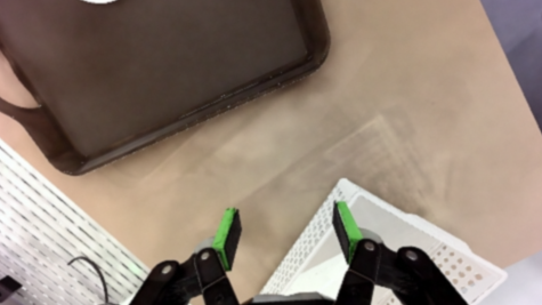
[request] Robot, how far are your fingertips from point 525,144? In cm, please. Roughly is fine.
[reply] 34
[request] Left or right of the claw is point 181,239?
[reply] left
[request] For the fingers to point straight at point 211,5, how much horizontal and vertical travel is needed? In cm, please. Roughly is fine.
[reply] 8 to the left, 17 up
[request] Along the approach axis only, how far from the fingertips to point 181,239? In cm, please. Roughly is fine.
[reply] 10
[request] Give the vertical distance between the gripper's pointing direction and point 181,239 in the hand-mounted camera view. In cm, please. Roughly is fine.
[reply] 15 down
